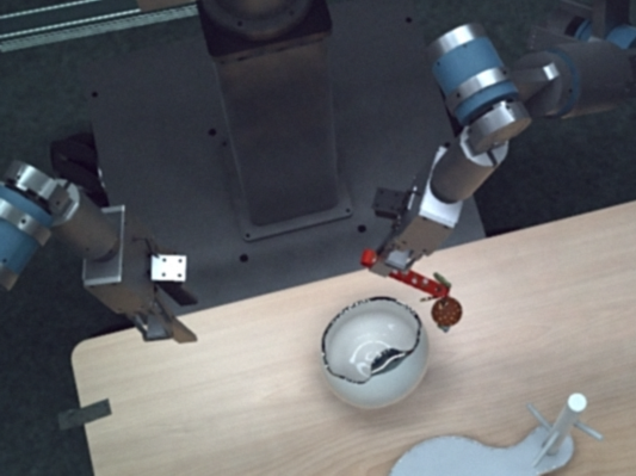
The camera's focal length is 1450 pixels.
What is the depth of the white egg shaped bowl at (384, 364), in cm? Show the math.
Physical size: about 14.1 cm
Edges: (334, 393), (415, 312)
Size in pixels = sqrt((415 - 334)^2 + (393 - 312)^2) = 115 px
Depth = focal length * physical size / size in pixels = 1450 * 14.1 / 115 = 177.8 cm
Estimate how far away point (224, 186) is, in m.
2.262
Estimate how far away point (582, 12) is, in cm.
156.9
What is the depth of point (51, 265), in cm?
257.0
